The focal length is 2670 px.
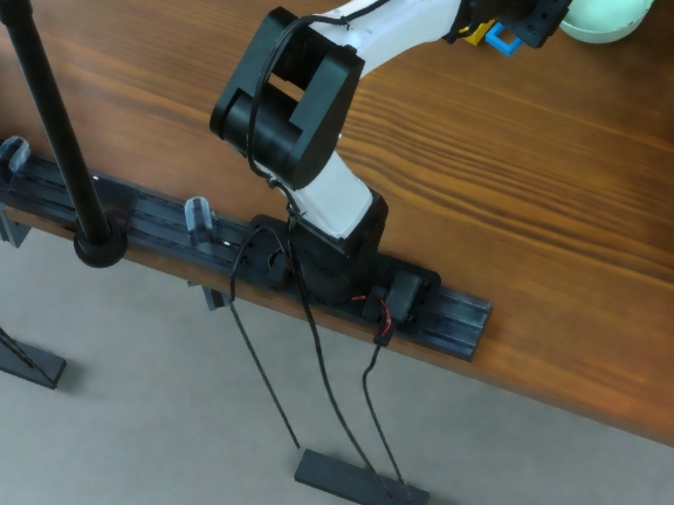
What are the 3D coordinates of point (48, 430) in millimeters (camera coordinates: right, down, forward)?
(-370, 229, 3431)

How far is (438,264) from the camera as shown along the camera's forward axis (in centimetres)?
264.1

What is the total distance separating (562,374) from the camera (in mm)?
2581

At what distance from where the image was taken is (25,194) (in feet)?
8.853

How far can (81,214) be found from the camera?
2587mm

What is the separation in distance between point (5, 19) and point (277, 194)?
49.9 centimetres

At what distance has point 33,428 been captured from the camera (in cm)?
343.4

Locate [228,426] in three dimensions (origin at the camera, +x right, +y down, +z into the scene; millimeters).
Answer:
(-138, 222, 3412)

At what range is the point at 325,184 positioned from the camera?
236.6cm

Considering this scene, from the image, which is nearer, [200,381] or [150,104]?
[150,104]

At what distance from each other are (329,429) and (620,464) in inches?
14.60

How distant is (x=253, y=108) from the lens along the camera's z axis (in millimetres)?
2202

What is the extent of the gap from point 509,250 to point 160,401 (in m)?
0.908

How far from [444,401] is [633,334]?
2.722 feet

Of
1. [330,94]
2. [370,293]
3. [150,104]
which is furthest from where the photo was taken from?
[150,104]

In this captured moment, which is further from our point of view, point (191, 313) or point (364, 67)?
point (191, 313)

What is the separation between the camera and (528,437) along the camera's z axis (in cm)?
337.0

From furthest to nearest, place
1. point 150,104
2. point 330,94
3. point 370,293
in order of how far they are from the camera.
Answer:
1. point 150,104
2. point 370,293
3. point 330,94

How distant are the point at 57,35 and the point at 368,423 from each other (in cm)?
82.3

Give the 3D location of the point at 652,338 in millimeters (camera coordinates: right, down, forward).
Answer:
(305, 83, 2589)

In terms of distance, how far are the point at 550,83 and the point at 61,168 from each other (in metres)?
0.525

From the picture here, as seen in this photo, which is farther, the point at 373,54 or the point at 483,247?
the point at 483,247

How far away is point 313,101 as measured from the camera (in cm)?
222.1
